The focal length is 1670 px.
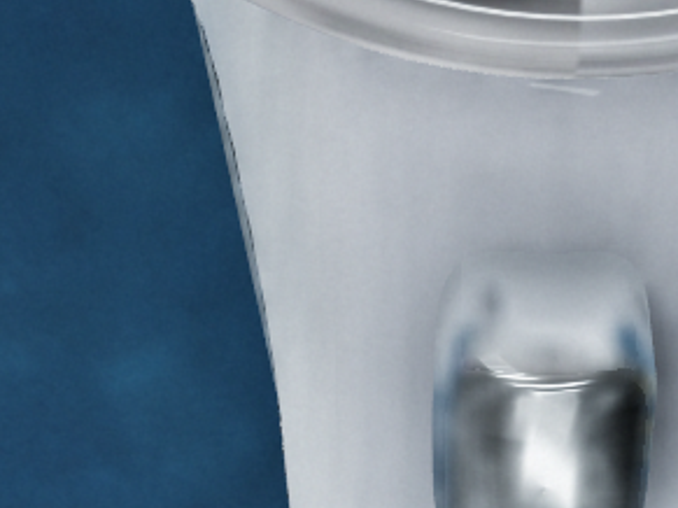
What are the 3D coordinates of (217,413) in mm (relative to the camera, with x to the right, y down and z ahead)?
(-15, 20, 215)

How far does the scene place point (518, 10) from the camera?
6.6 cm

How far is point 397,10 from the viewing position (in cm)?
6.6

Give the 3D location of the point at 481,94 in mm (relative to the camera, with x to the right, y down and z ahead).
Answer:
(7, -8, 83)

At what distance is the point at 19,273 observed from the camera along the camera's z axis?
203 mm

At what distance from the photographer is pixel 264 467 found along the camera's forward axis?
0.724 feet

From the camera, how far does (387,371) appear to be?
95 mm

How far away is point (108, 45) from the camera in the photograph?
7.22 inches

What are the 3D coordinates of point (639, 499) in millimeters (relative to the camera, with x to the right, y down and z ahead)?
(17, 14, 92)

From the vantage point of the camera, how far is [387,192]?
88 mm

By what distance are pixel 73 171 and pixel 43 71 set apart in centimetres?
1.3

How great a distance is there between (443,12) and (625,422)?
0.03 meters

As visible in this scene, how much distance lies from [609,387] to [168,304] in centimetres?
12.5

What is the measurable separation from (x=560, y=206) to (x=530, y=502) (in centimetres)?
1.6

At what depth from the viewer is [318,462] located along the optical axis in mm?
105

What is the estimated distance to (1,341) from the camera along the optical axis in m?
0.21
